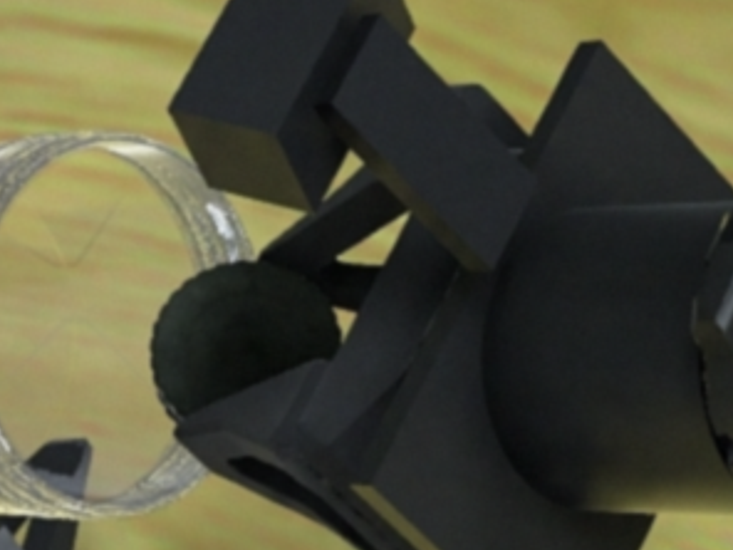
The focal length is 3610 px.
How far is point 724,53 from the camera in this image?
0.969 metres

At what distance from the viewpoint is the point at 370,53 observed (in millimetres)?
624

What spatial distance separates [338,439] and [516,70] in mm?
316

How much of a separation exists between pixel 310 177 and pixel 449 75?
1.112ft

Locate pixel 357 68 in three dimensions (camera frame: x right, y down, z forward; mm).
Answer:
(-2, -36, 622)

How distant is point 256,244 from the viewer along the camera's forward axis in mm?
937

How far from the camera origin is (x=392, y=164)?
0.627 metres

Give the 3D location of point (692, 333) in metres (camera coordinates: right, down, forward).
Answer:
(0.055, 0.010, 0.615)

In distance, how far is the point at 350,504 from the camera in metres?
0.676

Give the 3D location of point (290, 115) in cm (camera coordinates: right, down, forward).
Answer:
(-1.3, -2.7, 61.4)

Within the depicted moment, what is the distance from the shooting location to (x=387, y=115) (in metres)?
0.626

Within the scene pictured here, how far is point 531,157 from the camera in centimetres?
67.5

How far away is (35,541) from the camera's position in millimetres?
810

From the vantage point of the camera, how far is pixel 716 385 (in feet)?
2.022
